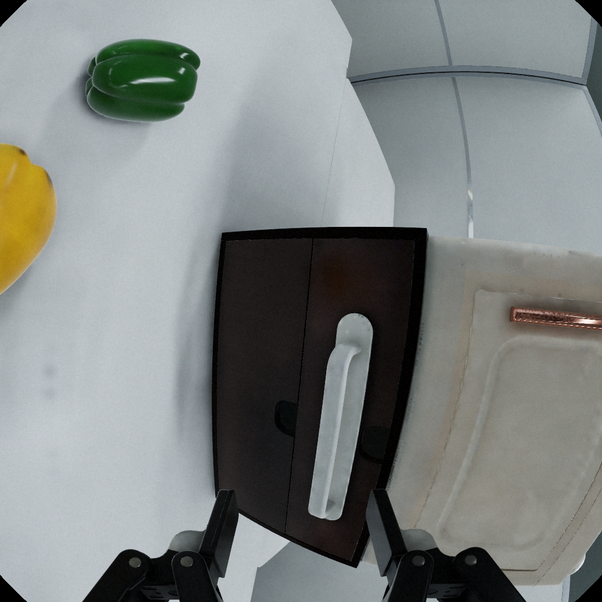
Where along the depth axis is the dark brown drawer cabinet at column 291, row 467, counting from the camera? Give it in centimeters.
=> about 24.5 centimetres
what depth is the green bell pepper at column 154, row 67 at
Give it in centimeters.
=> about 12.3 centimetres
How long would a straight line from the dark brown drawer cabinet at column 291, row 467 to pixel column 496, row 258 be? Give it in centimeters.
=> about 25.9 centimetres
Are the camera and pixel column 497, row 276 separated by more than 30 centimetres? Return a boolean.
=> false
